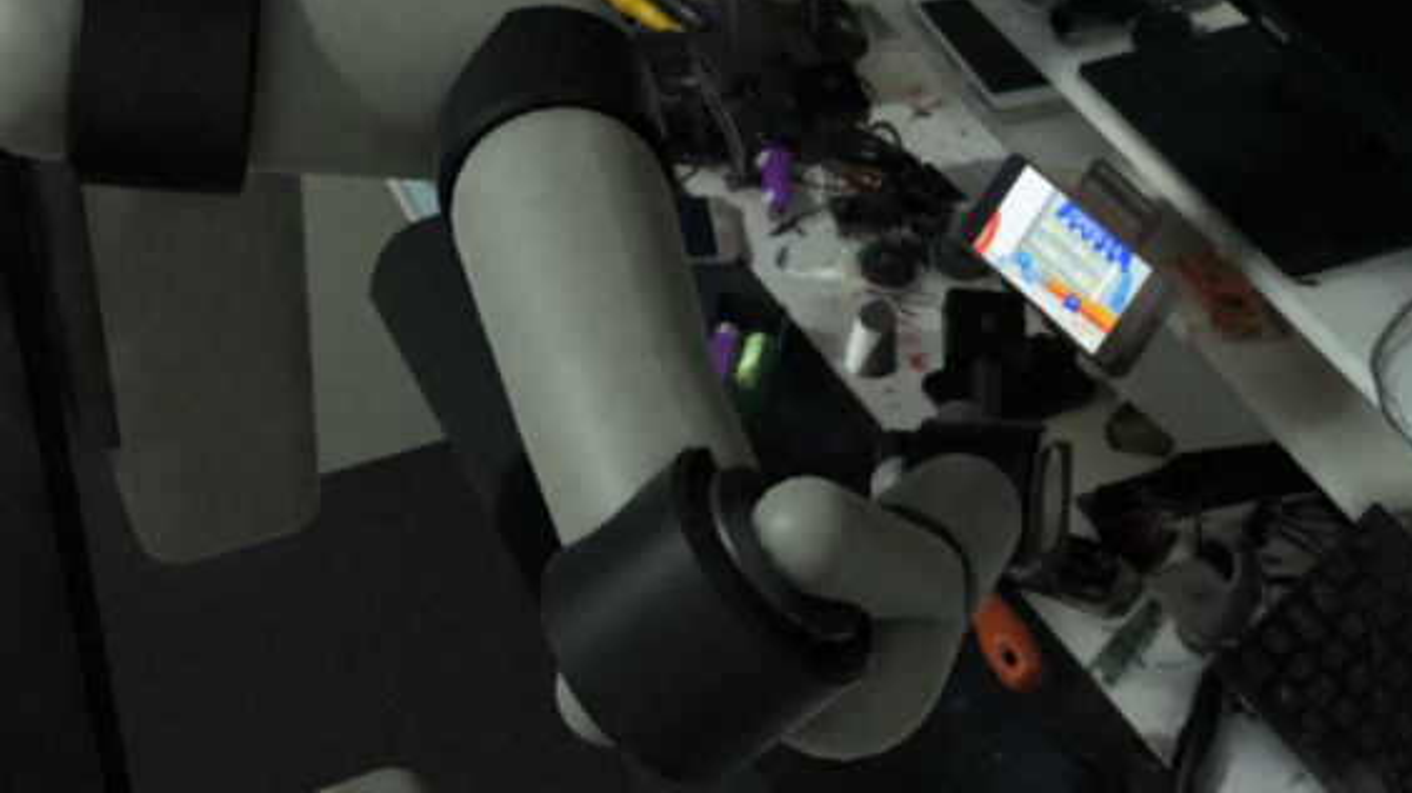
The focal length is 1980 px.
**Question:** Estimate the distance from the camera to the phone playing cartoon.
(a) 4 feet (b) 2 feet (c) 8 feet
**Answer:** a

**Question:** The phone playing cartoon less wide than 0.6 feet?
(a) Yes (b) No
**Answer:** a

